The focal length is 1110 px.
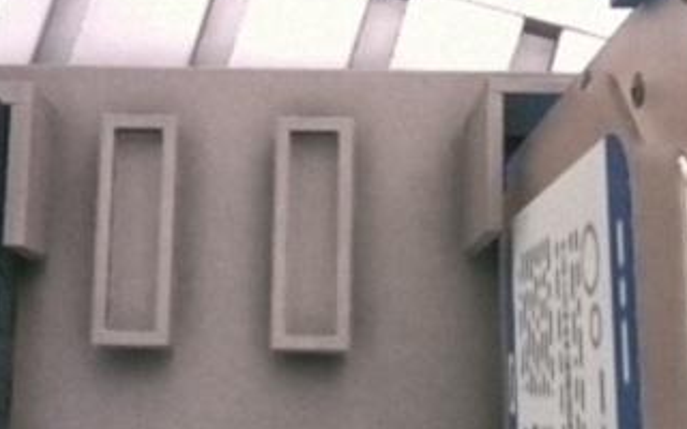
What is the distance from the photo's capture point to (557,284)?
0.203 m

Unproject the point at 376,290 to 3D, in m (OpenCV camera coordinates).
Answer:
(0.008, 0.019, 0.275)

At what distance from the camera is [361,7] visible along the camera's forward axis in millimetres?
292

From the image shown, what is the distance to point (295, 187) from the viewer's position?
270 mm

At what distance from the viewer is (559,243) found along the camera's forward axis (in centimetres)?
20.1

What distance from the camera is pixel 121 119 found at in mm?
268

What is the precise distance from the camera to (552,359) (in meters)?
0.207

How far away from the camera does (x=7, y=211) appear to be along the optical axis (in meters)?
0.251

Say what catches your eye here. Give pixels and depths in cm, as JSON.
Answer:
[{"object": "disk", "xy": [660, 301], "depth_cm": 14.4}]

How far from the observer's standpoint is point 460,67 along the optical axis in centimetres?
29.0
